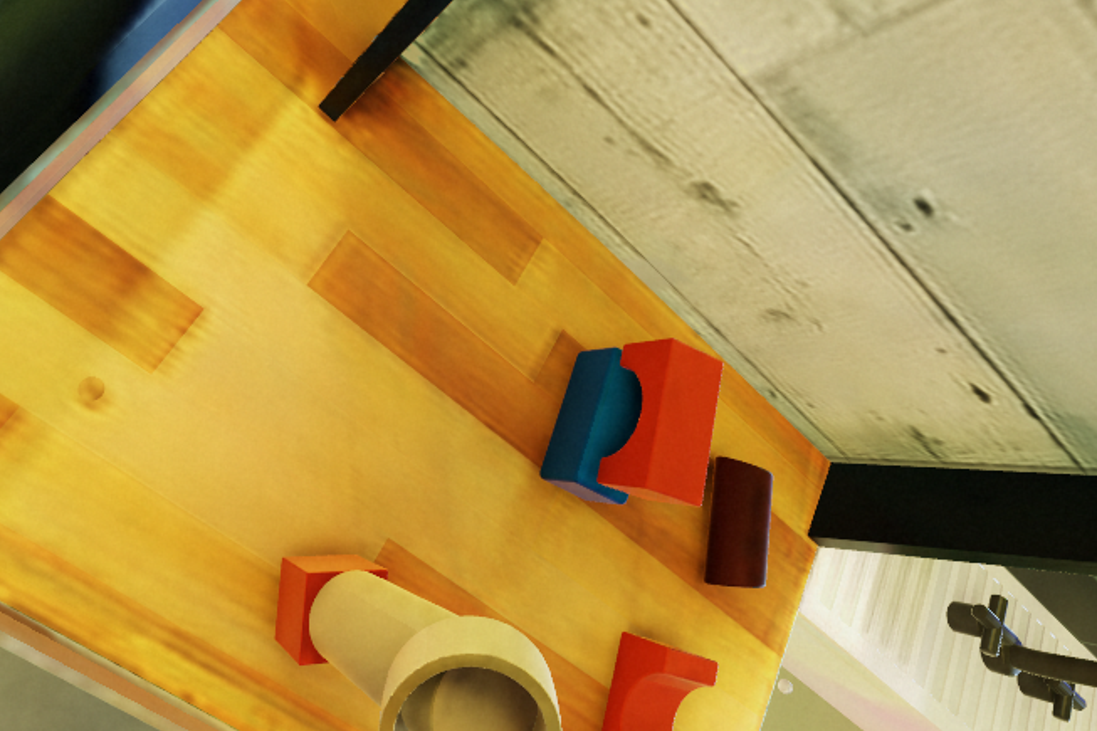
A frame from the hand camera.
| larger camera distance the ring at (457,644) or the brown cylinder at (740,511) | brown cylinder |
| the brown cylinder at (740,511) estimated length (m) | 0.06 |
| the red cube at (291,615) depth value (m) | 0.25 |
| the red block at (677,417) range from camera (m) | 0.29 |
